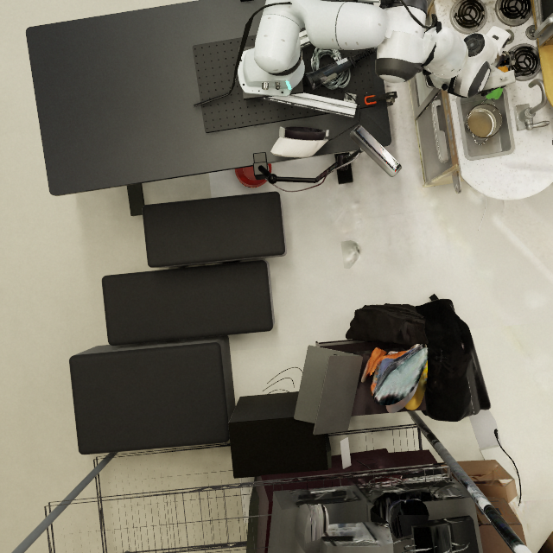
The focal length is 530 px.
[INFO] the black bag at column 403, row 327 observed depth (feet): 7.1
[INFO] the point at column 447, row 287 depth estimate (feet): 8.3
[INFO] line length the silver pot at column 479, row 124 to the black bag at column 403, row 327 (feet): 2.7
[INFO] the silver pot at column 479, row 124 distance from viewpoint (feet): 6.6
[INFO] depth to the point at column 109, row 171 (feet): 6.1
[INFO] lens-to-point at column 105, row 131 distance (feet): 6.1
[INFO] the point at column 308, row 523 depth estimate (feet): 5.6
